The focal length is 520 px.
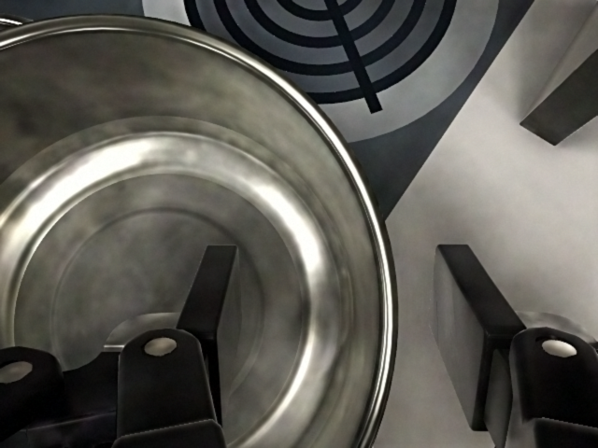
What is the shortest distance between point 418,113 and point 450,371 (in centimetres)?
8.6

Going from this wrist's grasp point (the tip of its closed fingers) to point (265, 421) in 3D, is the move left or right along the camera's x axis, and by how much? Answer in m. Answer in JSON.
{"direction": "left", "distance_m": 0.018}

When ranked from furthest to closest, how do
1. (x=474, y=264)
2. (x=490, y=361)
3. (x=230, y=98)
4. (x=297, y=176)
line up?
1. (x=297, y=176)
2. (x=230, y=98)
3. (x=474, y=264)
4. (x=490, y=361)

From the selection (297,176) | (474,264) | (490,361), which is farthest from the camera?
(297,176)

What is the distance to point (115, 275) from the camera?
0.501ft

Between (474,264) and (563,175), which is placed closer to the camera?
(474,264)

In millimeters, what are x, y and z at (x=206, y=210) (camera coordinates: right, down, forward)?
(-28, -4, 157)

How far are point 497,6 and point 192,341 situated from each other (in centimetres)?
15.0

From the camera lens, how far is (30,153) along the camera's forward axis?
14.6cm

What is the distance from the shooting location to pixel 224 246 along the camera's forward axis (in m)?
0.116

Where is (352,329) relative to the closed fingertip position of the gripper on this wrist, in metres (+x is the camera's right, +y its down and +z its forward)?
(0.005, 0.014, 0.013)

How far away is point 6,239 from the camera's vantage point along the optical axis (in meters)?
0.153

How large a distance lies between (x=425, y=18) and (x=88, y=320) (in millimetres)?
140

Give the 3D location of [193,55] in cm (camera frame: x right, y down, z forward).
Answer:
(-2.3, -3.7, 11.3)

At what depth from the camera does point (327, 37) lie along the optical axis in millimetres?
168

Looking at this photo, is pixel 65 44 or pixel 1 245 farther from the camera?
pixel 1 245

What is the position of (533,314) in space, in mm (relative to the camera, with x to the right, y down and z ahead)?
(42, 16, 94)

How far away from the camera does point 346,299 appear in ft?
0.472

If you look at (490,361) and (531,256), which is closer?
(490,361)

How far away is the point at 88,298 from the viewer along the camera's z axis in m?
0.151

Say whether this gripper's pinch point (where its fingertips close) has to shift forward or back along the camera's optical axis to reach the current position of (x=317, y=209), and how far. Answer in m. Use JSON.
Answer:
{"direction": "forward", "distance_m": 0.024}

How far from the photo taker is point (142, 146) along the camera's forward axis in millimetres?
158

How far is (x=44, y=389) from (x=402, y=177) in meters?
0.116

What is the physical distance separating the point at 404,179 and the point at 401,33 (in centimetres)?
4.9

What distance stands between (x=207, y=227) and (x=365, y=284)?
60mm

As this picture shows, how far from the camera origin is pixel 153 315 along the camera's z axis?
94mm

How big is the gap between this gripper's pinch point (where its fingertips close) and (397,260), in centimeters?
3.5
